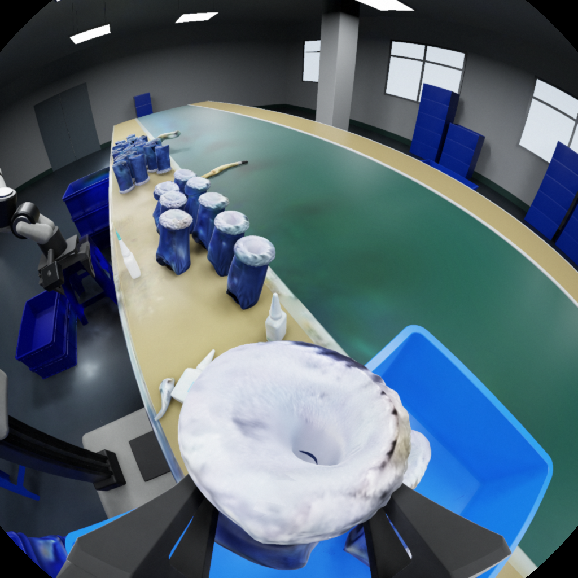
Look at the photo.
Query: Distance from camera to the blue cylinder at <123, 186> minus distance to the spot at <162, 280>: what is it in millimetres?
Result: 371 mm.
Query: Find the distance between the spot at <204, 501> and the camera. Report lengths in millimetres.
Result: 76 mm.
Query: Compared with the spot at <182, 371>, is the spot at <259, 388> farther from the camera? Reply YES or NO.
Result: NO.
Query: What's the distance to the spot at <305, 226> from the camera position in millimetres?
Result: 850 mm.
Query: What's the straight distance from the blue cylinder at <123, 186> over to the spot at <259, 388> in millimetres?
Result: 1355 mm.
Query: Measure how far the spot at <162, 280> and the spot at <204, 501> are from each other. Report lengths in millimetres.
Result: 673 mm.
Query: For the log: distance between the spot at <208, 419> and the spot at <305, 226> in millimetres?
Result: 821 mm.
Query: Distance of the spot at <204, 185> from the lens in millimetres?
Result: 720 mm.
